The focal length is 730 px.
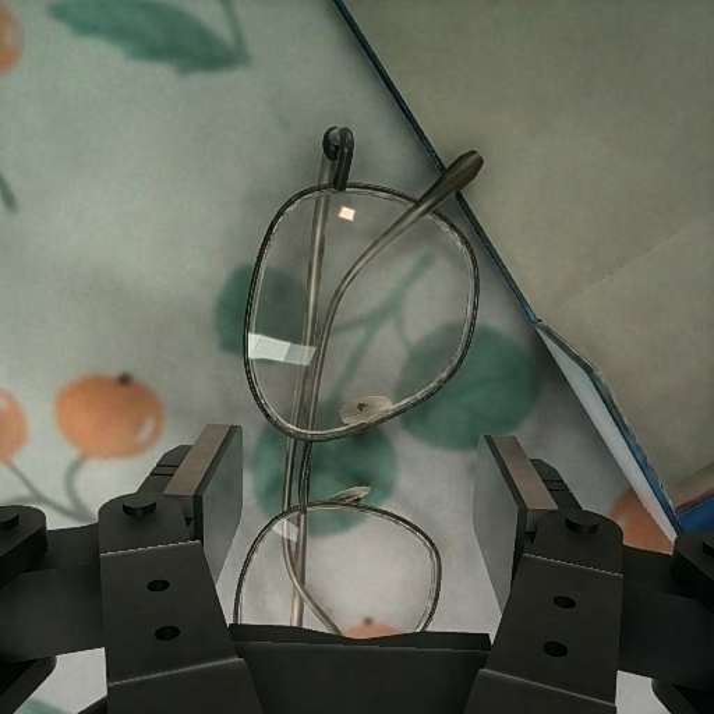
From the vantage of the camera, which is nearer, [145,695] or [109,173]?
[145,695]

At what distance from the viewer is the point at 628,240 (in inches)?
6.10

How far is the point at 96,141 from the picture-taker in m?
0.151

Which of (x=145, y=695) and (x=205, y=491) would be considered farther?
(x=205, y=491)

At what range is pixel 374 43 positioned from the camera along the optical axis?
5.72 inches

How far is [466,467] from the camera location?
172 mm

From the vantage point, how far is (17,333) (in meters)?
0.163

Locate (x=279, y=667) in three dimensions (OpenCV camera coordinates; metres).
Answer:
(-0.008, 0.033, 0.079)

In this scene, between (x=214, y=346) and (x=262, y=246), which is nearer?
(x=262, y=246)

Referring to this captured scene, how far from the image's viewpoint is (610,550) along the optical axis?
104 millimetres

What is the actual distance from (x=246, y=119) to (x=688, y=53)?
8.9 cm

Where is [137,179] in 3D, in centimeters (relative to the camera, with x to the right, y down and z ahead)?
(-4.6, -3.7, 15.3)

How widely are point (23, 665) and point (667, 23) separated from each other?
15.9 centimetres

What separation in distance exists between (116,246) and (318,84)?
0.179ft

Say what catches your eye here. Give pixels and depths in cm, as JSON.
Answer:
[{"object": "eyeglasses", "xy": [322, 392], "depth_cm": 15.1}]

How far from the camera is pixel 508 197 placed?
153 millimetres

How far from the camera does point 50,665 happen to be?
0.109 m
